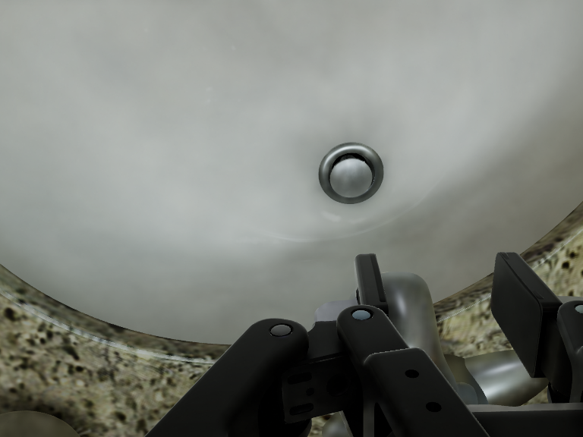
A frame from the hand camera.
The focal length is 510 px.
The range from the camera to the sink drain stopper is 17.0 inches.
